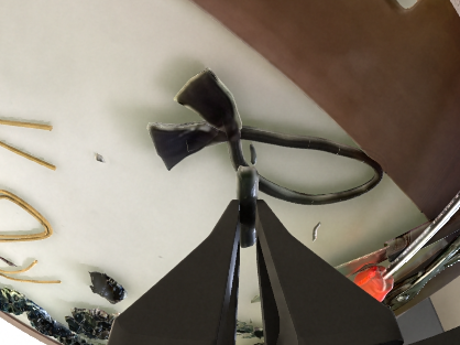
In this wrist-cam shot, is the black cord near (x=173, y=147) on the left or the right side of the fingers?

left

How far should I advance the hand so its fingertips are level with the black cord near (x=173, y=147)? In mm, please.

32

